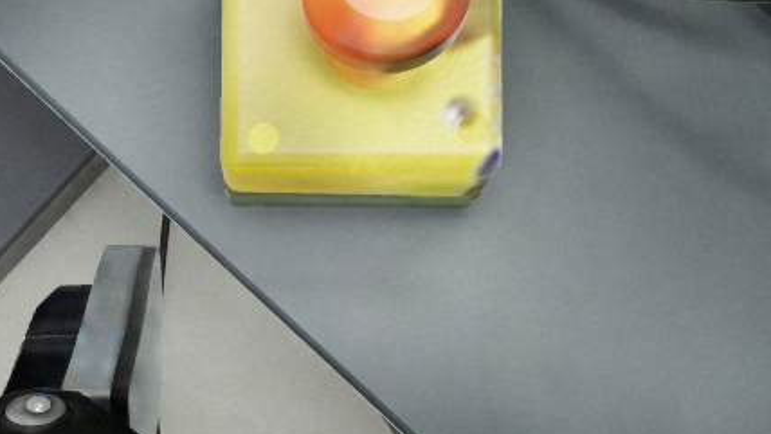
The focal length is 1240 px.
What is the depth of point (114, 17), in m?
0.37
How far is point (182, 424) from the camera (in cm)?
107.6
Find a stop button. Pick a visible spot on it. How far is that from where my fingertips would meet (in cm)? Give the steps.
Where the fingertips would meet: at (482, 274), depth ≈ 16.8 cm
Stop button: at (370, 69), depth ≈ 28.4 cm
Ahead = object depth − fingertip depth = 28.4 − 16.8 = 11.6 cm
Right of the fingertips ≈ -0.2 cm
Down from the fingertips ≈ -2.9 cm
Straight-line distance = √(ahead² + right² + down²) = √(11.6² + (-0.2)² + (-2.9)²) = 12.0 cm
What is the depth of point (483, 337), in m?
0.35
